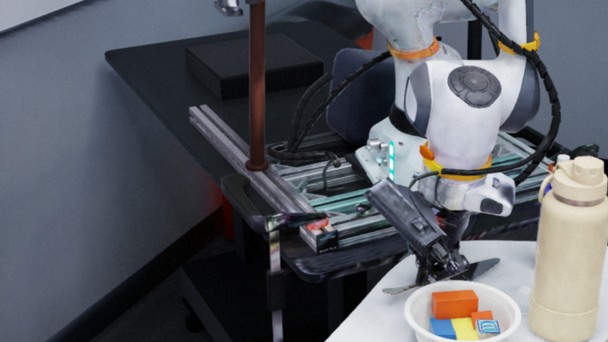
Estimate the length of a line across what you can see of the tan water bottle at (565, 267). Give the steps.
Real size ≈ 8.9 cm
Endpoints: (535, 263), (603, 272)
Apparent size = sqrt((603 - 535)^2 + (272 - 263)^2) = 69 px
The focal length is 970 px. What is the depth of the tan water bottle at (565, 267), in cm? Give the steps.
Distance from the camera = focal length * real size / apparent size = 970 * 8.9 / 69 = 125.1 cm
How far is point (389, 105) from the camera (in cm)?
181.6
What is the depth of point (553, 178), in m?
1.259
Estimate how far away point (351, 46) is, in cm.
244.0
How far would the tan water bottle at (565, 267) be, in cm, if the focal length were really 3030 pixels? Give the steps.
Distance from the camera = focal length * real size / apparent size = 3030 * 8.9 / 69 = 390.8 cm
